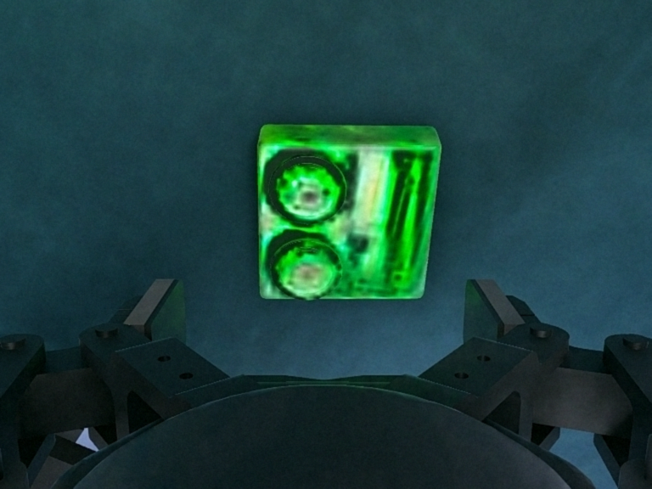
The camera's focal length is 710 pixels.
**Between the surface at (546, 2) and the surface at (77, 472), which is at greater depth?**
The surface at (546, 2)

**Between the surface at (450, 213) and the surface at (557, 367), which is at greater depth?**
The surface at (450, 213)

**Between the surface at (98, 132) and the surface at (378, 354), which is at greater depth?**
The surface at (378, 354)

